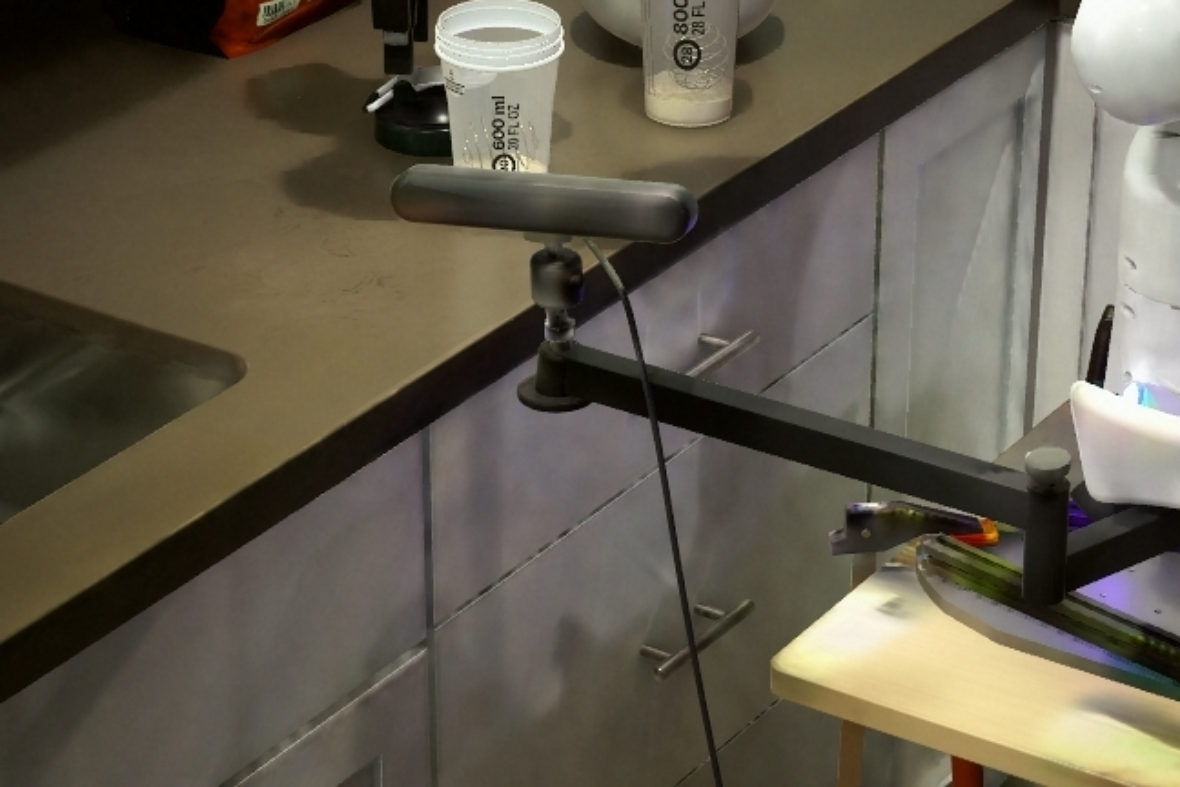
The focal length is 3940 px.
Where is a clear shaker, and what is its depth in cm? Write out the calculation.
Location: (687, 37)
Endpoints: (643, 63), (735, 63)
Size in pixels = 735 − 643 = 92 px
Real size ≈ 6.9 cm
Depth = focal length × real size / size in pixels = 3940 × 6.9 / 92 = 295.5 cm
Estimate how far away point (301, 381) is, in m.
2.59
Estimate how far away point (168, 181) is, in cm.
288.1
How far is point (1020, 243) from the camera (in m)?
3.38
